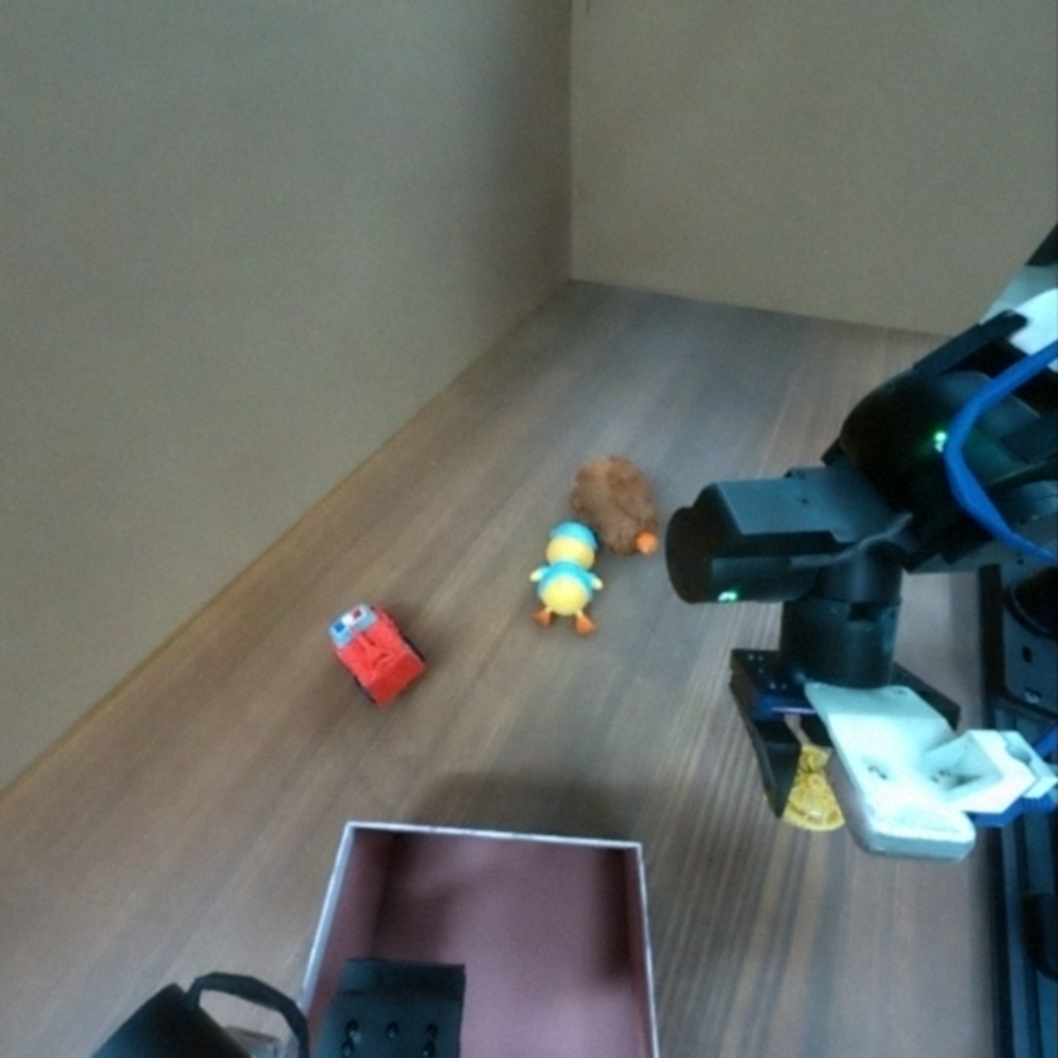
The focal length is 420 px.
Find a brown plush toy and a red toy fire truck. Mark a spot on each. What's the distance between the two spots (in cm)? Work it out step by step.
Brown plush toy: at (604, 506), depth: about 45.9 cm
Red toy fire truck: at (384, 668), depth: about 36.3 cm
Difference in the image plane: about 25.3 cm
Depth difference = 45.9 - 36.3 = 9.6 cm
Total distance = sqrt(difference in the image plane^2 + depth difference^2) = sqrt(25.3^2 + 9.6^2) = 27.1 cm
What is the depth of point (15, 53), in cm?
26.4
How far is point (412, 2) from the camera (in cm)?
45.2
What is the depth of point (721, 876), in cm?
31.3
